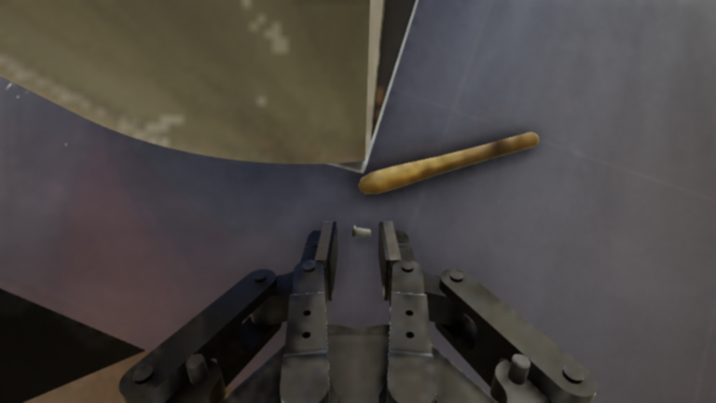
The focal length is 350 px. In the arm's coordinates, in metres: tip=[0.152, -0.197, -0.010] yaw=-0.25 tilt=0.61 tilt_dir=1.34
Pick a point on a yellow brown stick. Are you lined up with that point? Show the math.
Yellow brown stick: at (447, 161)
Spot straight below the gripper: (358, 245)
Offset right in the picture ~ 0.053 m
Offset up in the picture ~ 0.048 m
Picture right, in the arm's axes = (cos(yaw), sin(yaw)) = (cos(-0.25), sin(-0.25)) = (0.969, -0.247)
Picture up, in the arm's axes = (-sin(yaw), cos(yaw)) = (0.247, 0.969)
Move = offset right * picture right + offset up * picture up = 0.053 * (0.969, -0.247) + 0.048 * (0.247, 0.969) = (0.063, 0.033) m
Goal = tip + move = (0.152, -0.197) + (0.063, 0.033) = (0.215, -0.164) m
Length of the move = sqrt(0.063**2 + 0.033**2) = 0.071 m
Lined up (within 0.02 m)? 0.071 >= 0.02, so no
